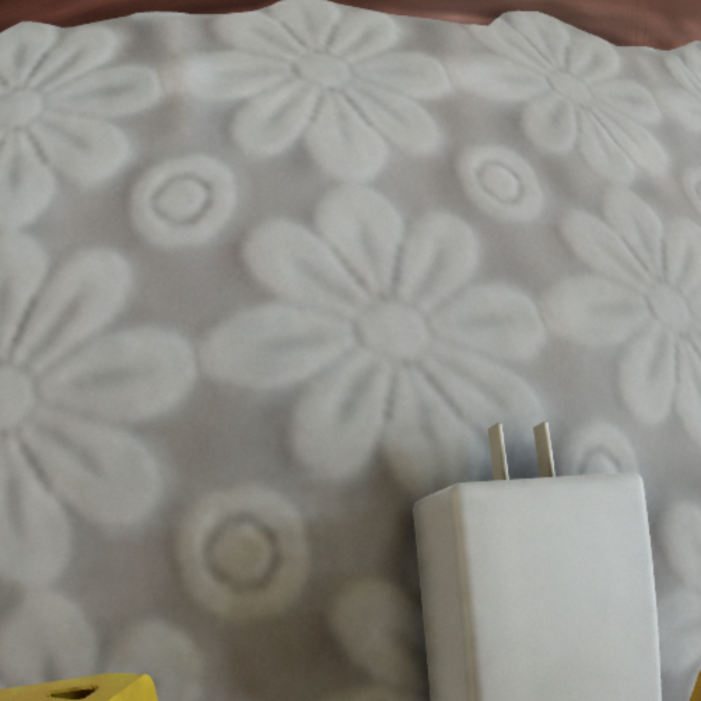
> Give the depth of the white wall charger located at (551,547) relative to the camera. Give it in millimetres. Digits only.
117
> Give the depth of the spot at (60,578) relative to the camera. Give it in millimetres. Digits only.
122
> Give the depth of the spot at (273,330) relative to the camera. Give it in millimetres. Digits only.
153
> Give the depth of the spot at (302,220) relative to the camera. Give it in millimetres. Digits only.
167
